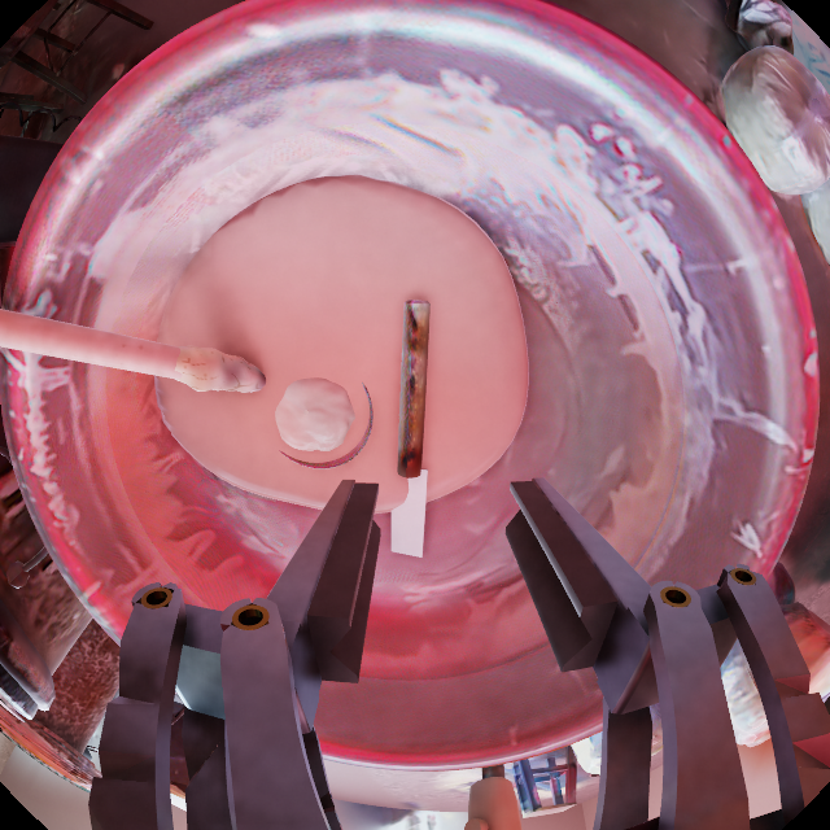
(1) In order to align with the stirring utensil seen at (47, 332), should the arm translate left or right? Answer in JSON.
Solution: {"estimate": "left"}
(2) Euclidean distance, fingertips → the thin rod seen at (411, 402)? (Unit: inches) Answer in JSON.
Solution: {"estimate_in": 6.3}
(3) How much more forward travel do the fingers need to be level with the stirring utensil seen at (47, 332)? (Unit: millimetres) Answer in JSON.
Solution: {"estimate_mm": 45}
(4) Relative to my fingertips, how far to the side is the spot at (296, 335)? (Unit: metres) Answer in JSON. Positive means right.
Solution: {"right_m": -0.097}
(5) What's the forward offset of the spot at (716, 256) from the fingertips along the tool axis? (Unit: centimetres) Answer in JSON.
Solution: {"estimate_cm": 3.0}
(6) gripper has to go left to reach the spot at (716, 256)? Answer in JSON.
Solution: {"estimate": false}
